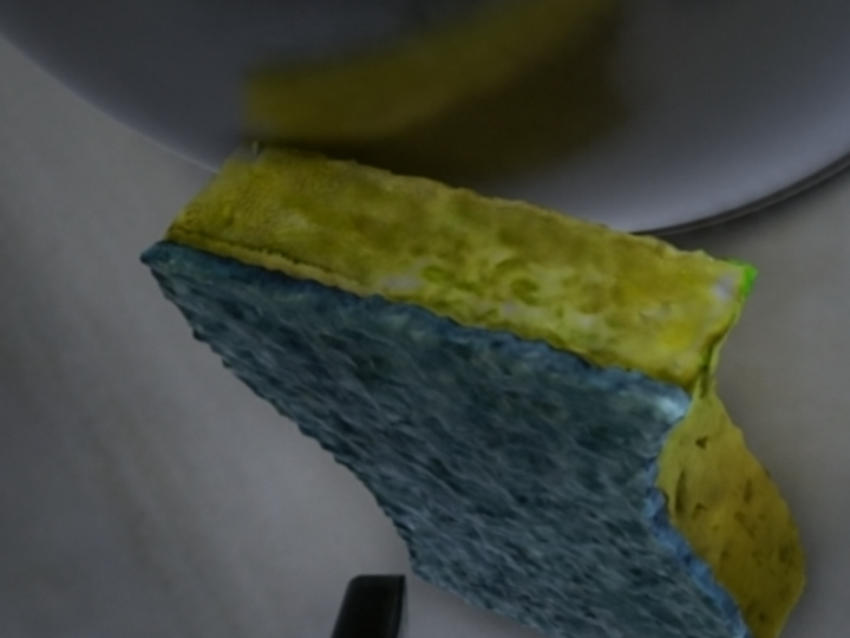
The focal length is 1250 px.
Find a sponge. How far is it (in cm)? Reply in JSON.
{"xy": [413, 342], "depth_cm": 13.6}
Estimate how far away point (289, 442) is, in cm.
27.0
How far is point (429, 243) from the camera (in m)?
0.143
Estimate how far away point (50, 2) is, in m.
0.146
